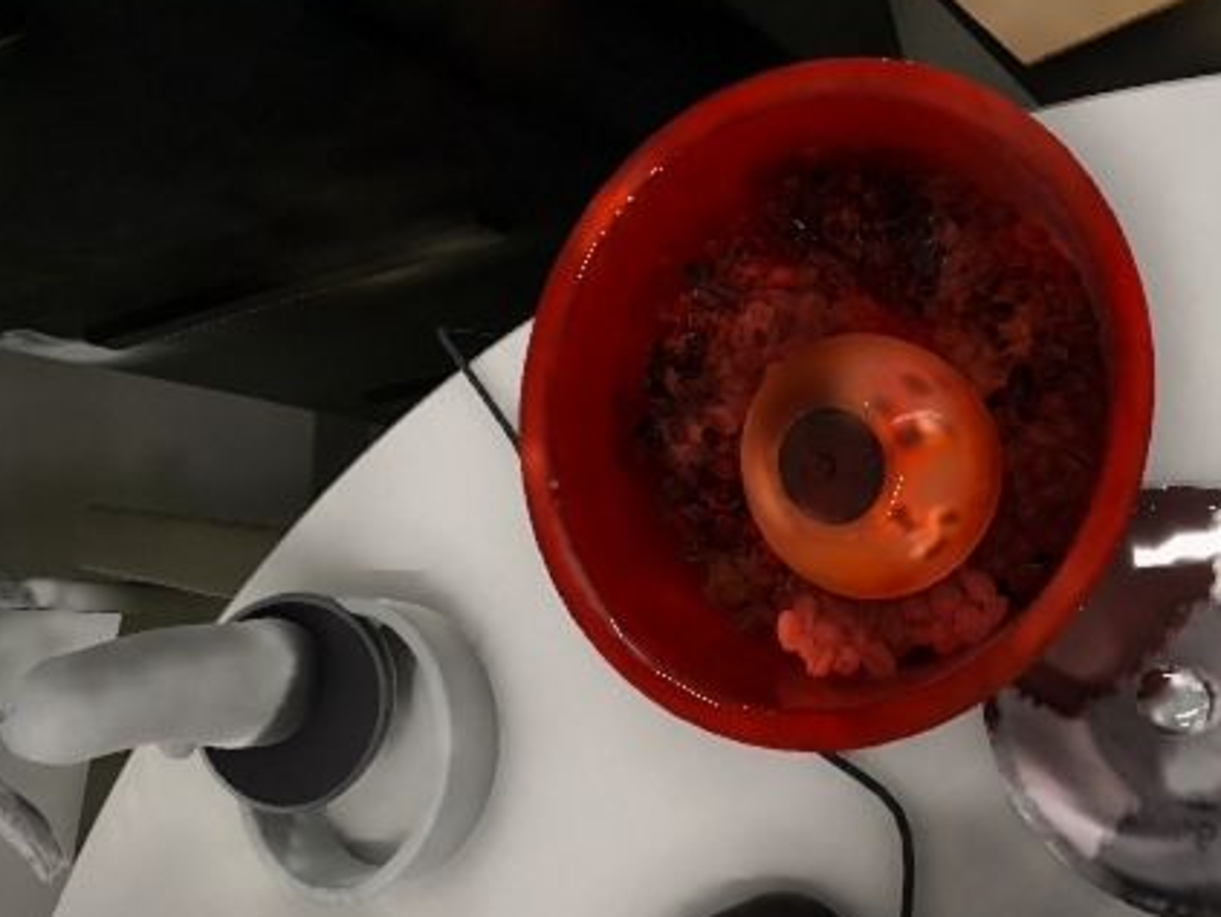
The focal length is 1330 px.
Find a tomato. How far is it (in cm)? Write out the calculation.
Location: (883, 452)
Opposite edges: (774, 370), (963, 559)
Span in pixels = sqrt((963 - 774)**2 + (559 - 370)**2) = 267 px
Actual span ~ 6.1 cm
Depth = focal length * actual span / span in pixels = 1330 * 6.1 / 267 = 30.4 cm
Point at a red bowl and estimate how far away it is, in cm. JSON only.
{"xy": [559, 446], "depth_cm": 35.5}
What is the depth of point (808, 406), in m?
0.304
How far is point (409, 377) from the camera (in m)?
1.218
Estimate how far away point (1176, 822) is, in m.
0.291
